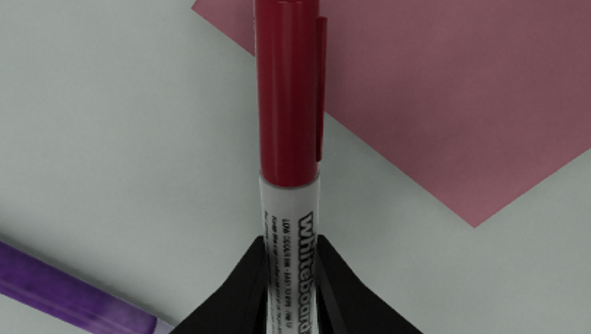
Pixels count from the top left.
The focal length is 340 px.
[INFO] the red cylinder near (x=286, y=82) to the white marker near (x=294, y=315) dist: 81 millimeters
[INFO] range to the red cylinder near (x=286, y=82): 70 millimeters
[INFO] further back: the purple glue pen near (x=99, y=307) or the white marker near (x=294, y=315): The purple glue pen
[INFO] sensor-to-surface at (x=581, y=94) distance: 103 millimeters
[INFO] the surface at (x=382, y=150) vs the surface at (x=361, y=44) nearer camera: The surface at (x=361, y=44)
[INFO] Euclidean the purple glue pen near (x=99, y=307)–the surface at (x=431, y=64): 156 millimeters
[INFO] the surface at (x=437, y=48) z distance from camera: 94 millimeters
